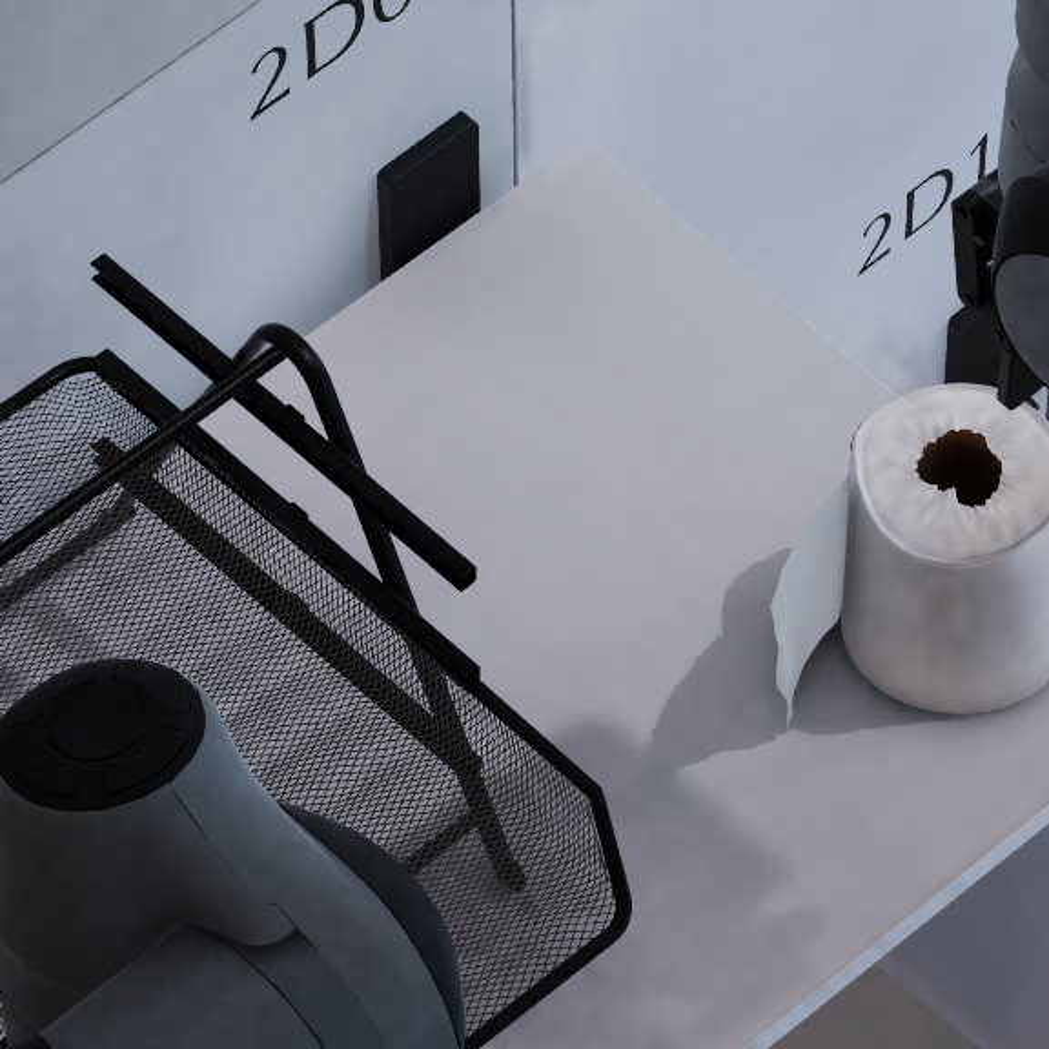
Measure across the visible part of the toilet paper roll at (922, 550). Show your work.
True size ≈ 13.7 cm
Endpoints: (909, 393), (937, 712)
Apparent size = sqrt((937 - 909)^2 + (712 - 393)^2) = 320 px
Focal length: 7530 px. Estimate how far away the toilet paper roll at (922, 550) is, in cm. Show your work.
Depth = focal length * true size / apparent size = 7530 * 13.7 / 320 = 322.4 cm
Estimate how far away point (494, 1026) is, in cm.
295.6
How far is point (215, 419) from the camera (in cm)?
327.4
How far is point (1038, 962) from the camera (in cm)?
348.8
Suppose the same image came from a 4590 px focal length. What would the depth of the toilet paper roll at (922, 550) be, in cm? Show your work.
Depth = focal length * true size / apparent size = 4590 * 13.7 / 320 = 196.5 cm
